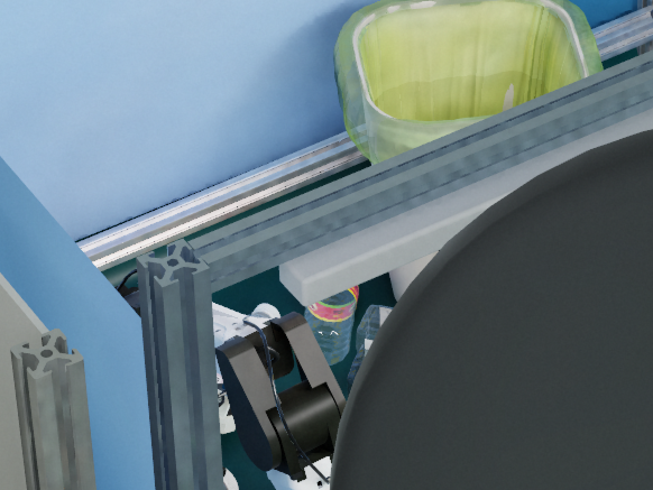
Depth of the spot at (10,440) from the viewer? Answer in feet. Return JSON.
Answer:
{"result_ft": 8.6}
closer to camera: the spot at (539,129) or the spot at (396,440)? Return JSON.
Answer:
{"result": "spot at (396,440)"}
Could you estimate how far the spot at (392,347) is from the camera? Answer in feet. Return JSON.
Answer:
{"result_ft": 7.1}
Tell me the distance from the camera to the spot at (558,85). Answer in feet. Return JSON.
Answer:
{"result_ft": 12.4}
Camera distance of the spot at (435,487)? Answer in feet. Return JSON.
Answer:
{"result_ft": 7.2}
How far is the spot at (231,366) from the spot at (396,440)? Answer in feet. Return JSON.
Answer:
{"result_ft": 3.3}
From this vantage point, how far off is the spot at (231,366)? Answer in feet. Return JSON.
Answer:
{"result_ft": 10.4}
